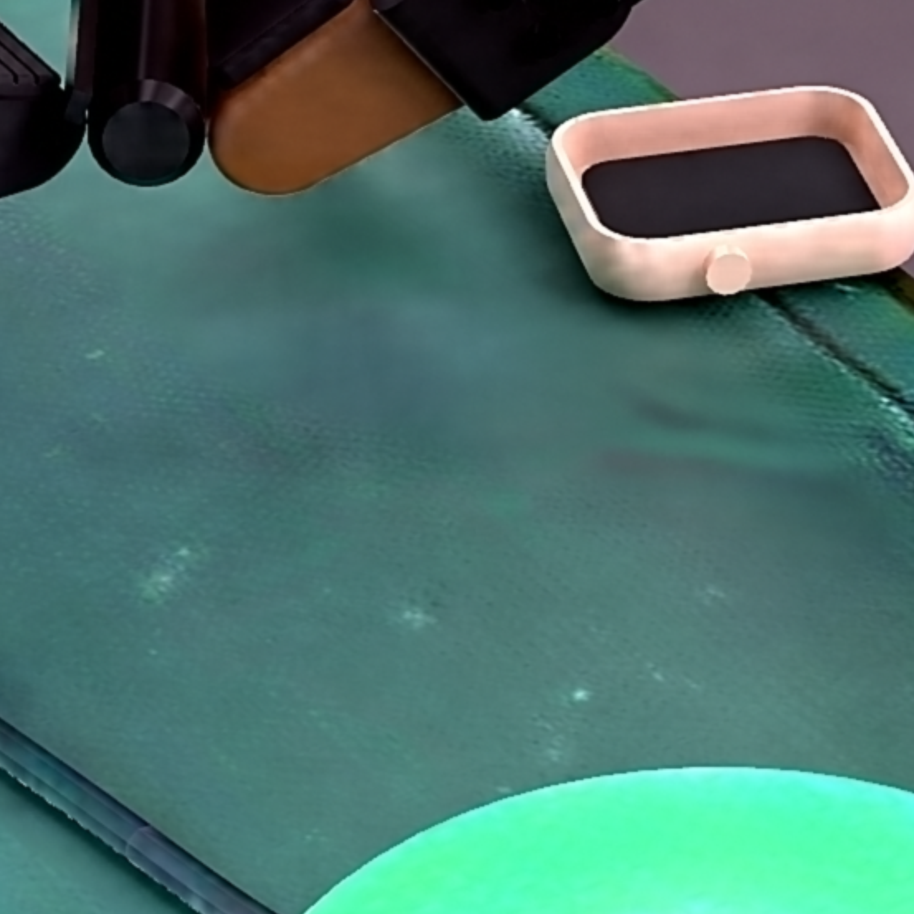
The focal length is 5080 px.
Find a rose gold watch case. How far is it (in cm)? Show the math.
Position in the image: (635, 235)
Opposite edges: (560, 215), (912, 171)
Apparent size = √((912 − 560)² + (215 − 171)²) = 355 px
True size ≈ 4.6 cm
Distance = focal length × true size ÷ apparent size = 5080 × 4.6 ÷ 355 = 65.8 cm
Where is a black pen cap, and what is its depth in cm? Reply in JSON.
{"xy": [131, 113], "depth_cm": 57.8}
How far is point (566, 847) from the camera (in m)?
0.418
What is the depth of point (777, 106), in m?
0.677
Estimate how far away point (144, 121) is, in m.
0.578
